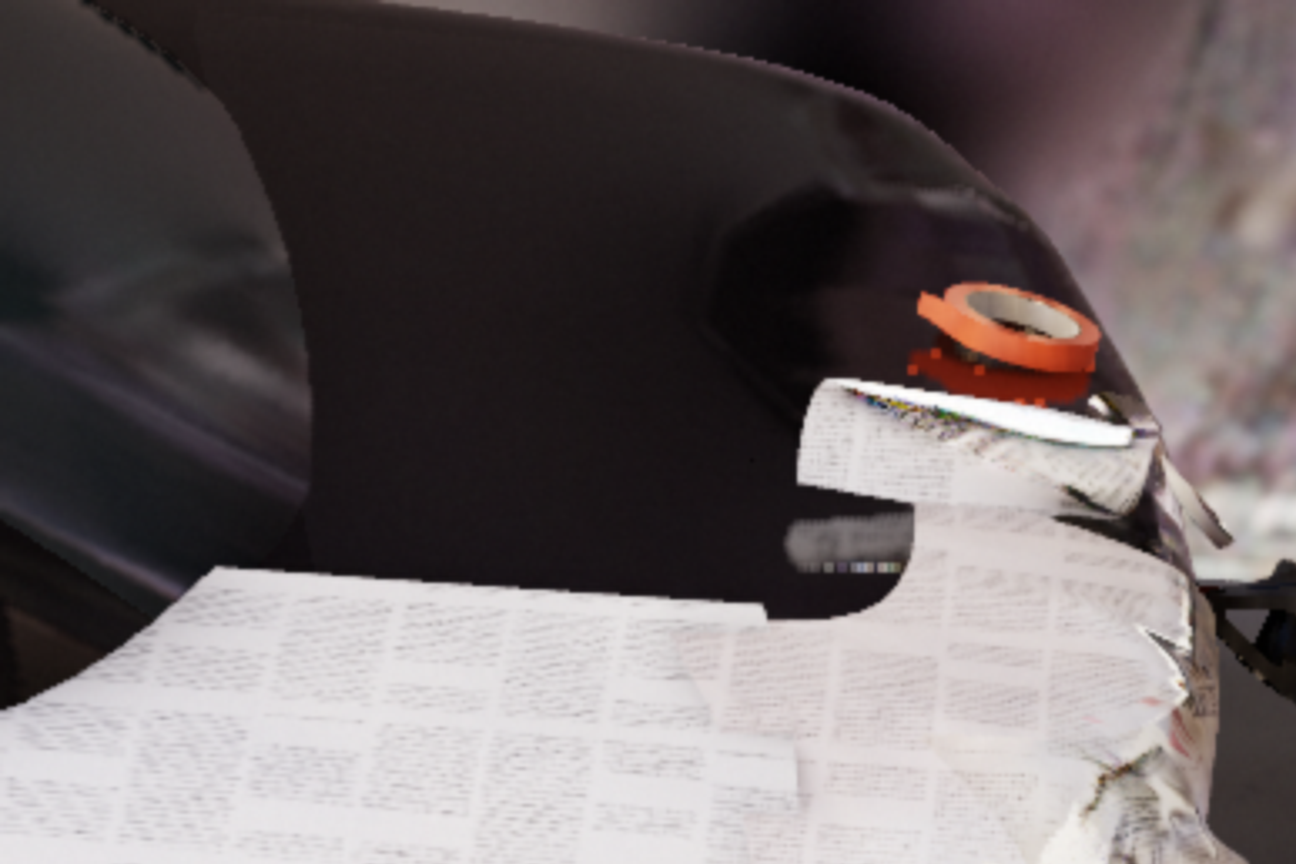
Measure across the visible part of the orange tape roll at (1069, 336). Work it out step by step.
True size ≈ 11.5 cm
Edges: (917, 301), (1098, 346)
Apparent size = sqrt((1098 - 917)^2 + (346 - 301)^2) = 187 px
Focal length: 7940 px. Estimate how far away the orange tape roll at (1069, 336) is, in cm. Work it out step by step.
Distance from the camera = focal length * true size / apparent size = 7940 * 11.5 / 187 = 488.3 cm
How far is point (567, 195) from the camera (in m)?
5.05
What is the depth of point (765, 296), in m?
4.93
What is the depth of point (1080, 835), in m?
4.33
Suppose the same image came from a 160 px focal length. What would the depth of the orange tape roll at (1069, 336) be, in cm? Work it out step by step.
Distance from the camera = focal length * true size / apparent size = 160 * 11.5 / 187 = 9.8 cm
